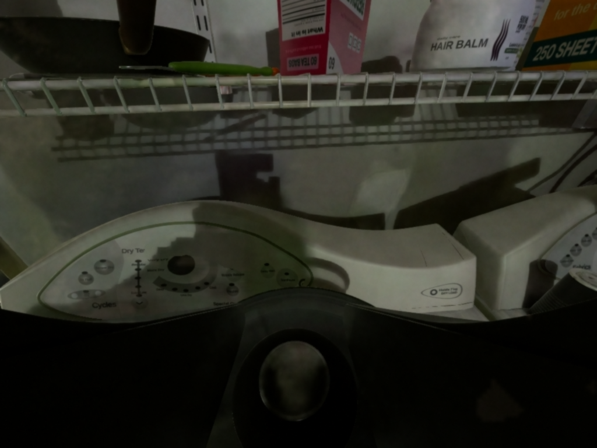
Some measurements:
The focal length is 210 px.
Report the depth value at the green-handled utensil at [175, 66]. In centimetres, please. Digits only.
17.2
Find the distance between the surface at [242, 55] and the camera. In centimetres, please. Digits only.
42.1
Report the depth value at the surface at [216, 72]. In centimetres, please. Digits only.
19.7
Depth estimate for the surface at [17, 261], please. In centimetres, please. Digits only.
56.8
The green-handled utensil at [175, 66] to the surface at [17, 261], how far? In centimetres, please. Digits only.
79.3
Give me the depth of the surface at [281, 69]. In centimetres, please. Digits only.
27.4
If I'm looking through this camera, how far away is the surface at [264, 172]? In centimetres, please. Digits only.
55.0
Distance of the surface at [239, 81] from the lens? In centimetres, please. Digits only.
17.7
